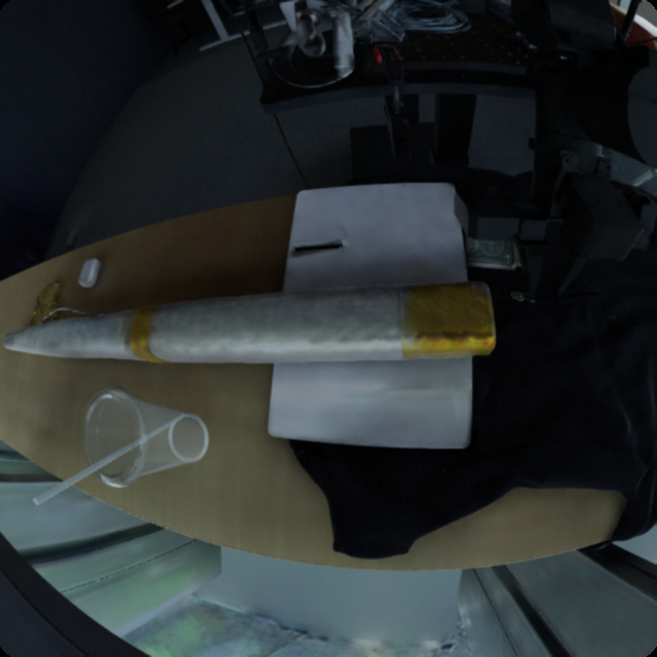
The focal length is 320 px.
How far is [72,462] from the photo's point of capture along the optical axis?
37.1 cm

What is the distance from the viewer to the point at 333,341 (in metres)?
0.257

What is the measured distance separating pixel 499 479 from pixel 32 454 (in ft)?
2.558

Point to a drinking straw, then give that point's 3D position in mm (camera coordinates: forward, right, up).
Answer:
[61, 487], at (148, -193, -114)

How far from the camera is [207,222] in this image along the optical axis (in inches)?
17.13

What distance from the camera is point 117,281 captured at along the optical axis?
0.449m

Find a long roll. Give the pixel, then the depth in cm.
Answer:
[138, 337], 30.9 cm

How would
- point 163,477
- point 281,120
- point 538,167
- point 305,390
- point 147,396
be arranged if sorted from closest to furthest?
1. point 538,167
2. point 305,390
3. point 163,477
4. point 147,396
5. point 281,120

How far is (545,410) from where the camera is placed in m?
0.250

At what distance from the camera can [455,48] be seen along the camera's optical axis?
0.266 meters

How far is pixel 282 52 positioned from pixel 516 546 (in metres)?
0.699

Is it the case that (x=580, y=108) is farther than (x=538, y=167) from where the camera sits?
No

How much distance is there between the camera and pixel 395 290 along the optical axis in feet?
0.838

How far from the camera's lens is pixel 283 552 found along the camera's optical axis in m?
0.281

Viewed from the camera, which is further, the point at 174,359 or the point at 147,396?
the point at 147,396

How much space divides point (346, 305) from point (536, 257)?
0.170m

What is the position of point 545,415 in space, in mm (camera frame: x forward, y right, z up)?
(247, 210, -84)

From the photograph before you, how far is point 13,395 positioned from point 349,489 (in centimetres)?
77.8

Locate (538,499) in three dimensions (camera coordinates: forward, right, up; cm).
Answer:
(24.3, 21.8, -17.8)
